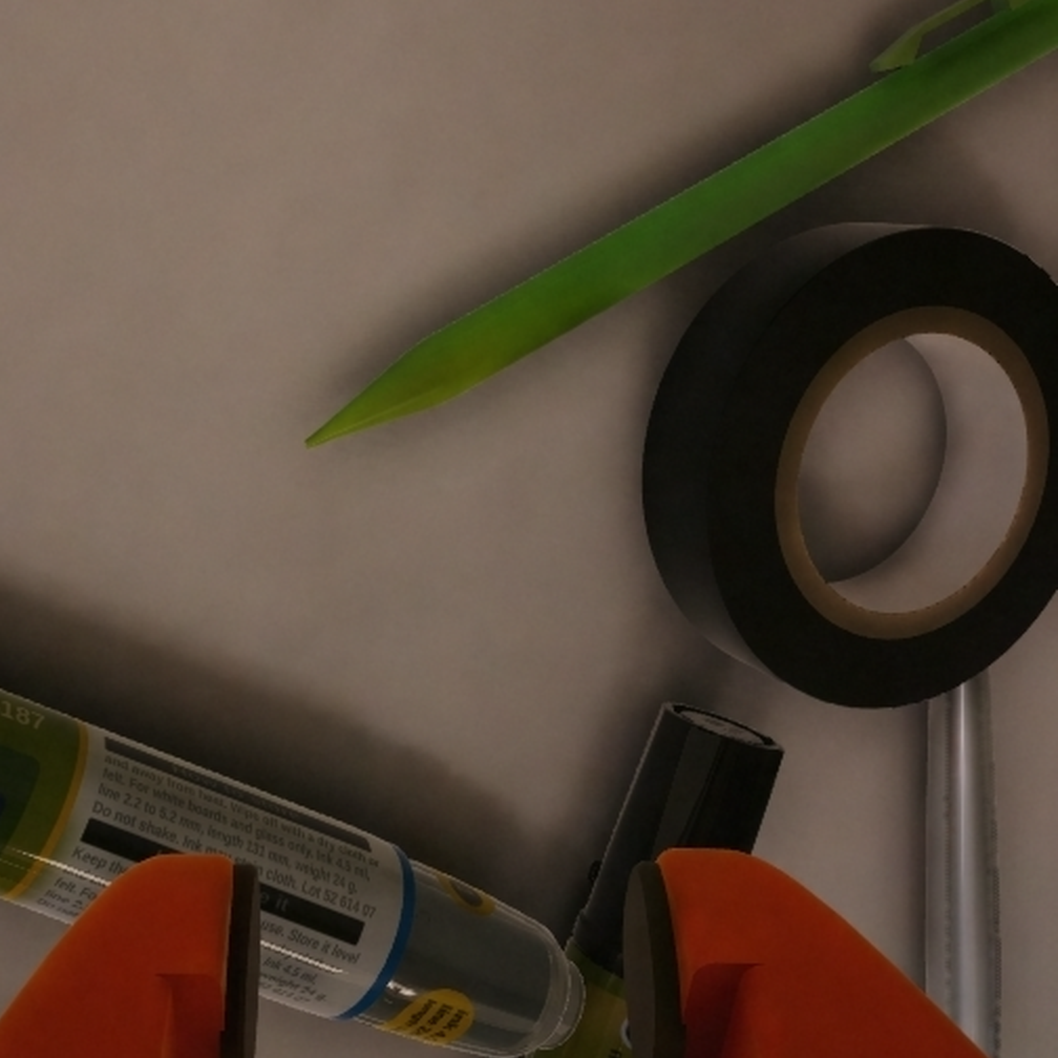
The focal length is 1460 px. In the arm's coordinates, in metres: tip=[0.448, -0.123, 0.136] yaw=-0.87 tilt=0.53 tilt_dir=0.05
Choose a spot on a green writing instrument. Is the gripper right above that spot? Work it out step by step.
Green writing instrument: at (844, 139)
Spot straight below the gripper: (100, 461)
Error right in the picture ≈ 0.094 m
Error up in the picture ≈ 0.037 m
Picture right, in the arm's axes = (cos(yaw), sin(yaw)) = (cos(-0.87), sin(-0.87)) = (0.645, -0.764)
Picture up, in the arm's axes = (-sin(yaw), cos(yaw)) = (0.764, 0.645)
Move = error right × picture right + error up × picture up = 0.094 × (0.645, -0.764) + 0.037 × (0.764, 0.645) = (0.089, -0.048) m
Goal = tip + move = (0.448, -0.123) + (0.089, -0.048) = (0.537, -0.171) m
Length of the move = √(0.089² + (-0.048)²) = 0.101 m
Lined up (within 0.02 m)? 0.101 ≥ 0.02, so no
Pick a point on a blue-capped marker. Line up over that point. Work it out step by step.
Blue-capped marker: at (1, 754)
Spot straight below the gripper: (100, 461)
Error right in the picture ≈ -0.015 m
Error up in the picture ≈ -0.027 m
Picture right, in the arm's axes = (cos(yaw), sin(yaw)) = (cos(-0.87), sin(-0.87)) = (0.645, -0.764)
Picture up, in the arm's axes = (-sin(yaw), cos(yaw)) = (0.764, 0.645)
Move = error right × picture right + error up × picture up = -0.015 × (0.645, -0.764) + (-0.027) × (0.764, 0.645) = (-0.030, -0.006) m
Goal = tip + move = (0.448, -0.123) + (-0.030, -0.006) = (0.418, -0.129) m
Length of the move = √((-0.030)² + (-0.006)²) = 0.031 m
Already lined up (within 0.02 m)? 0.031 ≥ 0.02, so no
